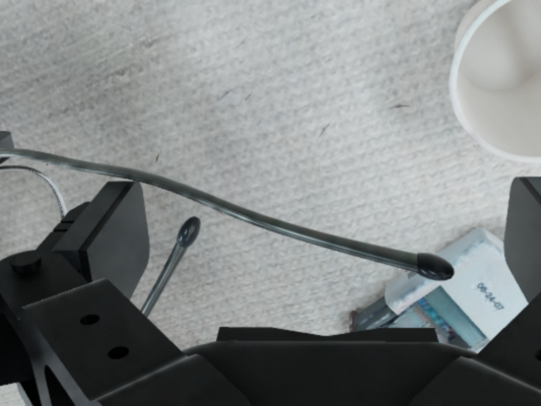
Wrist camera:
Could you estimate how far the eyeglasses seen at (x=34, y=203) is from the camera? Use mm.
approx. 209 millimeters
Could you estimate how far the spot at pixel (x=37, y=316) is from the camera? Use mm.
approx. 83 millimeters
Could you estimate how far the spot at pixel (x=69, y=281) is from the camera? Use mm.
approx. 101 millimeters
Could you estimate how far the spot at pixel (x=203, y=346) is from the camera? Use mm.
approx. 86 millimeters
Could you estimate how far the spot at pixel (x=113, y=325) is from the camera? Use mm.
approx. 81 millimeters
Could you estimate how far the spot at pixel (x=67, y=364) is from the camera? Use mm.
approx. 74 millimeters
